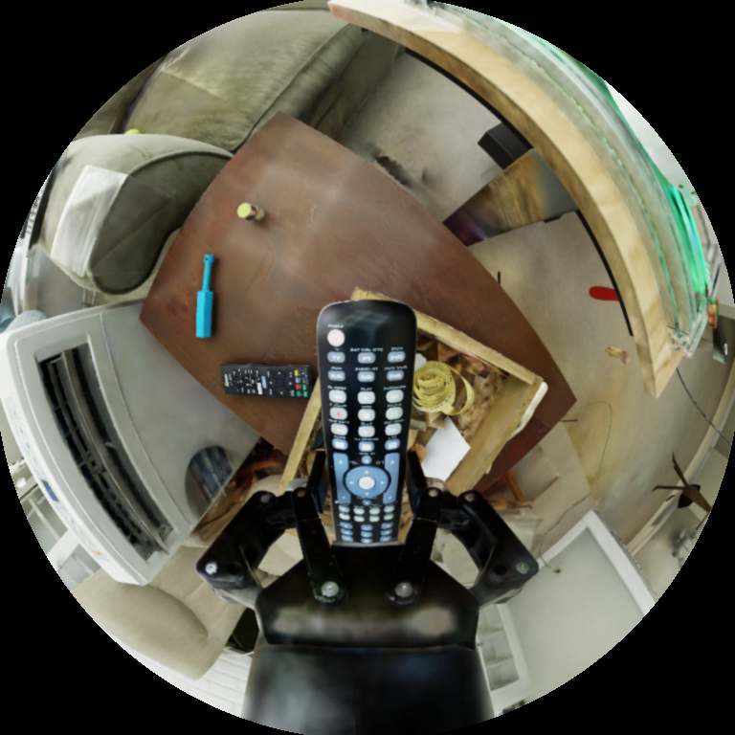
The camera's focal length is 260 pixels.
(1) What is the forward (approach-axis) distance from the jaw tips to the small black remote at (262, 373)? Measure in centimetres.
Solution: Approx. 15.5cm
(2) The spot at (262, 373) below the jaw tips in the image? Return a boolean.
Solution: False
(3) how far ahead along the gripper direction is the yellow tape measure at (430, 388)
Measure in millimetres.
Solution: Approx. 133mm
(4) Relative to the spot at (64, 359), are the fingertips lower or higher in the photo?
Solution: Lower
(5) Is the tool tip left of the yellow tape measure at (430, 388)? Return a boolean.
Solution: True
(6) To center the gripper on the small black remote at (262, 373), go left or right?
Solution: Left
